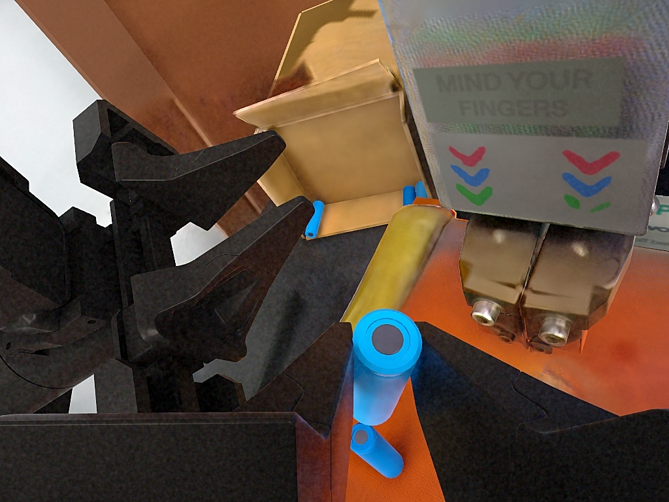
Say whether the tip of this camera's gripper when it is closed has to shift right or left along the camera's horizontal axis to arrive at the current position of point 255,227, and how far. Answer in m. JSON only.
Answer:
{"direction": "left", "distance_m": 0.042}

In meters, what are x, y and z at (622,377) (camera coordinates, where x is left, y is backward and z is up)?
(-0.147, -0.226, -0.065)

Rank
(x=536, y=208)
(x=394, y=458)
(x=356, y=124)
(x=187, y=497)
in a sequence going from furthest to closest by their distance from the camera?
(x=356, y=124) > (x=394, y=458) > (x=536, y=208) > (x=187, y=497)

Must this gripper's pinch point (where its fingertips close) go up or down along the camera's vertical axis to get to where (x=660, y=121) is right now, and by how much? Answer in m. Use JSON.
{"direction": "up", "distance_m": 0.054}

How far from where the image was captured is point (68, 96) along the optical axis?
59.5cm

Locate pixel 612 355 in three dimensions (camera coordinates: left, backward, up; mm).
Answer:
(-147, -234, -56)

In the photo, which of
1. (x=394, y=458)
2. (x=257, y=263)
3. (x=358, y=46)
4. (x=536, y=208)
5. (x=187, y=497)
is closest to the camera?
(x=187, y=497)

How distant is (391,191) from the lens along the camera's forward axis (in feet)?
1.74

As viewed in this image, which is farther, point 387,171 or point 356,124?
point 387,171

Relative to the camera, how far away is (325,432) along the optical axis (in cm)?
5.4

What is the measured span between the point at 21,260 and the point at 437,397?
0.514ft

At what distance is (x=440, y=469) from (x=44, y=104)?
673mm

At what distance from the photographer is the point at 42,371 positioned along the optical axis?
20.4 centimetres

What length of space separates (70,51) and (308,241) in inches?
15.66

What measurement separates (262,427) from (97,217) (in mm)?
715

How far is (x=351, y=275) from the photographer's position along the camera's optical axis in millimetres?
481

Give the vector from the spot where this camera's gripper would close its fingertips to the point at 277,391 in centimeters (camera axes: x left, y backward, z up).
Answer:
(1.8, 4.3, 0.2)

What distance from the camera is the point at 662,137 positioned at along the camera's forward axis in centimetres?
11.1

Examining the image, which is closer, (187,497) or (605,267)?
(187,497)

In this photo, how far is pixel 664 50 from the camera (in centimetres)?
9.5

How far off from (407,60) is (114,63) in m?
0.62

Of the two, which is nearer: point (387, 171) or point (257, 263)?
point (257, 263)

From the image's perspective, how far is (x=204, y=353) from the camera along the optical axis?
18.2cm

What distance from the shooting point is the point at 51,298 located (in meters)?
0.17

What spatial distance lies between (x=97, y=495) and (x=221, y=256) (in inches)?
5.74

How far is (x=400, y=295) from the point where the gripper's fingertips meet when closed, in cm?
19.9

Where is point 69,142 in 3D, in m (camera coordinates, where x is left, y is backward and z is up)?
(0.364, -0.607, 0.149)
